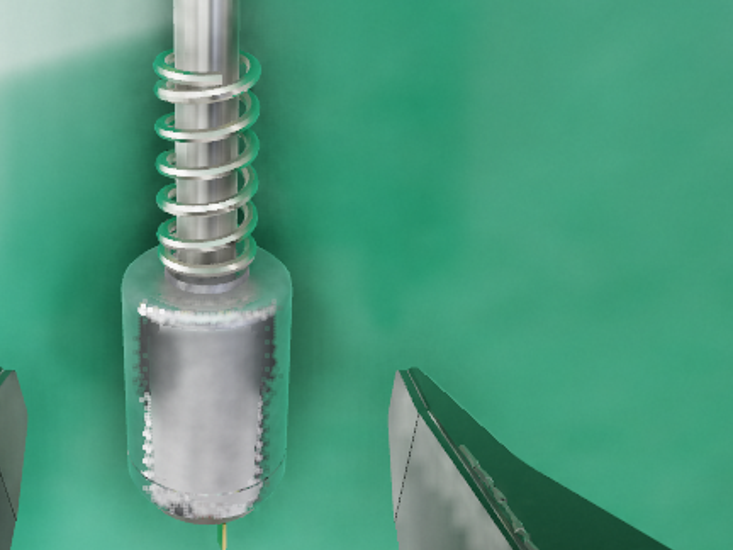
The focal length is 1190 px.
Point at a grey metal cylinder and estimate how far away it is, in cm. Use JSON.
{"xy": [201, 331], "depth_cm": 13.7}
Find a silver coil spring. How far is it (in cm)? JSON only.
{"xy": [168, 123], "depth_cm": 13.8}
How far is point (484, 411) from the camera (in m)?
0.17
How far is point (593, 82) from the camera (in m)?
0.14
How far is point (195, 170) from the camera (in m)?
0.13
